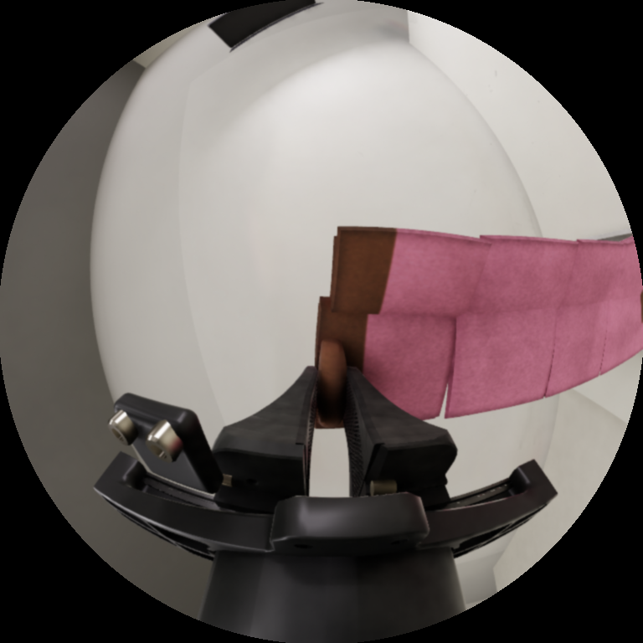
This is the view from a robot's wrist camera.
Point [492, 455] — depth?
0.469 m
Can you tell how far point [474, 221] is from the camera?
0.436 m
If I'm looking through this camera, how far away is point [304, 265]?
0.575 m
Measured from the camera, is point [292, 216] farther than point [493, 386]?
Yes
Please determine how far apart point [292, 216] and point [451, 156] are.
0.494 m
